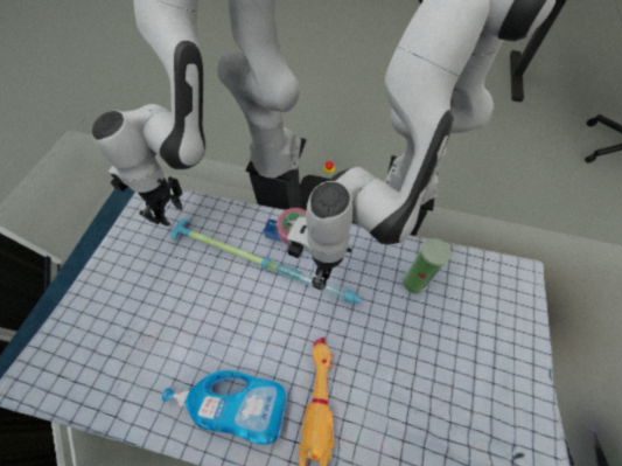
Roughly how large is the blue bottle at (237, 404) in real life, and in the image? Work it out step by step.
True size ≈ 23.0 cm
Opposite edges: (189, 391), (283, 417)
Apparent size = √((283 − 189)² + (417 − 391)²) = 98 px
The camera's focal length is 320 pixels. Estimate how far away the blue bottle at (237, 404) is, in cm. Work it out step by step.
Depth = focal length × true size / apparent size = 320 × 23.0 / 98 = 75.1 cm
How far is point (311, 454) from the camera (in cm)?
70.9
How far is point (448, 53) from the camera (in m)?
0.470
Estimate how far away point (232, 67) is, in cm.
86.8
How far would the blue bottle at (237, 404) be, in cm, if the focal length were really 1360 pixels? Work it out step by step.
Depth = focal length × true size / apparent size = 1360 × 23.0 / 98 = 319.2 cm
